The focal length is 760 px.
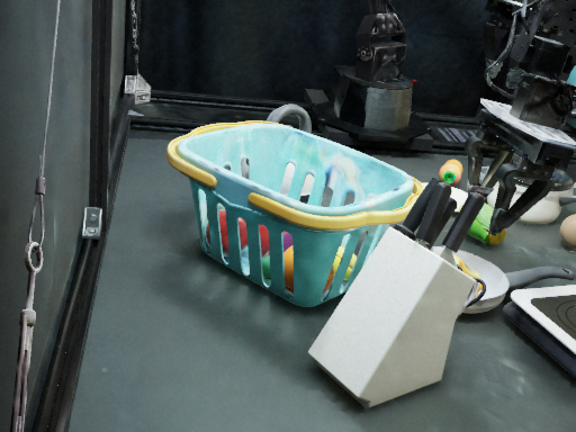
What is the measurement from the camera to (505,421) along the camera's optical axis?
66.9 cm

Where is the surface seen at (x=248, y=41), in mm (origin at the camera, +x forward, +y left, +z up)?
(1436, 75, 331)

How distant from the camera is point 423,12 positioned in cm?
146.2

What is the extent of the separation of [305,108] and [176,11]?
0.300 meters

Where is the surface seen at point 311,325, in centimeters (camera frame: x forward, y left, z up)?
(77.4, -2.4, -11.2)

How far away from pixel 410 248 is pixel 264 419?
0.191 m

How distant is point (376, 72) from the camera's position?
50.70 inches

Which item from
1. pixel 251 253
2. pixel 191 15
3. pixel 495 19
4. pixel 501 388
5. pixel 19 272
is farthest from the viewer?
pixel 191 15

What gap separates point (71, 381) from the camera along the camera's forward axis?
24.30 inches

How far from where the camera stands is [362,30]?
4.166 ft

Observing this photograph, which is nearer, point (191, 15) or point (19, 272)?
point (19, 272)

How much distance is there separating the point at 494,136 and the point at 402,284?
25.0 centimetres

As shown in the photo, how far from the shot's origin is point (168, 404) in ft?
2.083

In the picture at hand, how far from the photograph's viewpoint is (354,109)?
1296 mm

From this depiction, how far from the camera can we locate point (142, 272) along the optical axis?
32.74 inches

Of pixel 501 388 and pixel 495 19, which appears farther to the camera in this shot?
pixel 495 19

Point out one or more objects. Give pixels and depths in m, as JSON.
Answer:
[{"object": "teal basket", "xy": [196, 149], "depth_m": 0.862}, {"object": "knife block", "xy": [356, 347], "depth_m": 0.662}, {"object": "black handled knife", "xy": [469, 213], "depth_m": 0.643}]

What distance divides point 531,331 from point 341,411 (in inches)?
9.64
